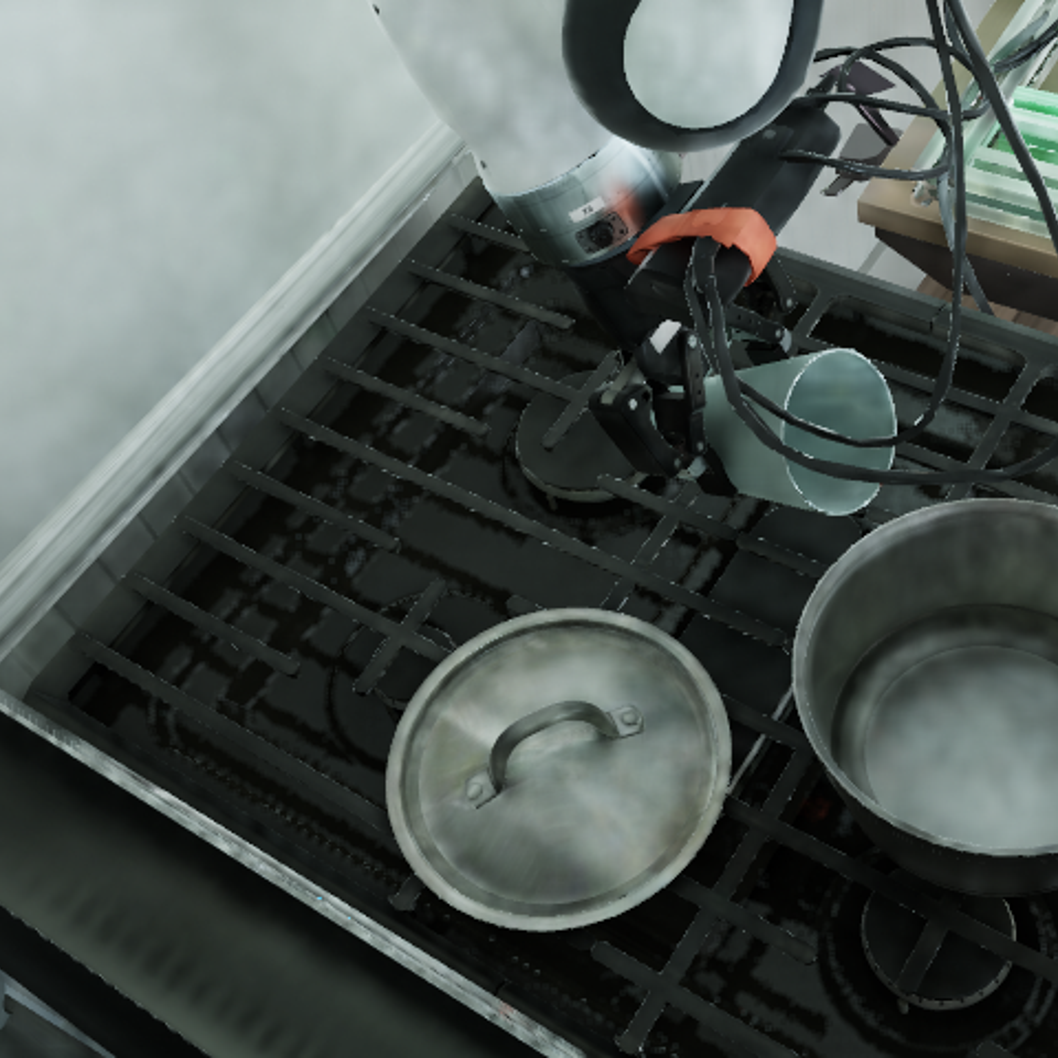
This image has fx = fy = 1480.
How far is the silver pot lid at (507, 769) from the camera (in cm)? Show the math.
Real size ≈ 19.5 cm
Edges: (387, 769), (731, 769)
Size in pixels = 731 − 387 = 344 px
Distance from the camera = focal length × real size ÷ size in pixels = 1480 × 19.5 ÷ 344 = 83.9 cm
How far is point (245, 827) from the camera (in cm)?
84.6
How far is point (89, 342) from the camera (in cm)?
98.5
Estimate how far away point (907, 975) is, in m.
0.730
